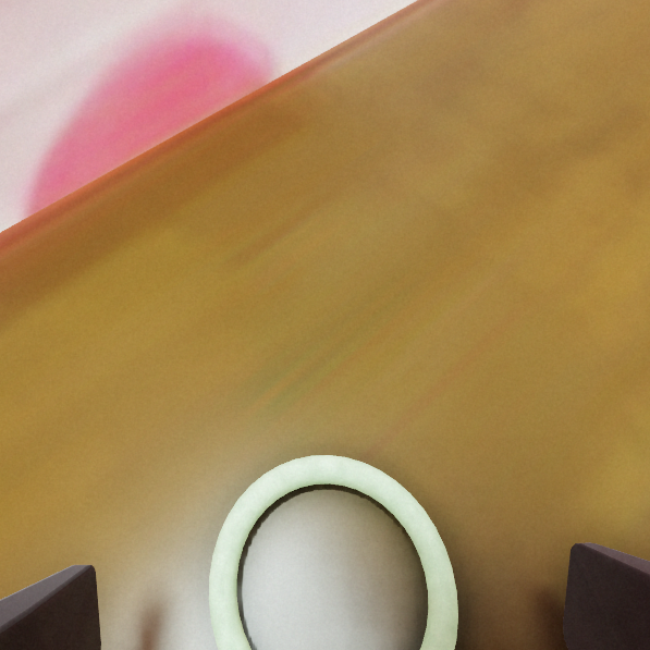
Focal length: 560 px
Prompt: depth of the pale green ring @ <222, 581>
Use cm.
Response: 9.2 centimetres

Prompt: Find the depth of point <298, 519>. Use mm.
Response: 104 millimetres

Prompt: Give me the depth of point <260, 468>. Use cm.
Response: 10.9 centimetres

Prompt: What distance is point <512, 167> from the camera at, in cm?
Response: 15.2 centimetres

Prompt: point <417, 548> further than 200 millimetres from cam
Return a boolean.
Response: False

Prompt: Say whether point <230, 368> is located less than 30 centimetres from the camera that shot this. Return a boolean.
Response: True

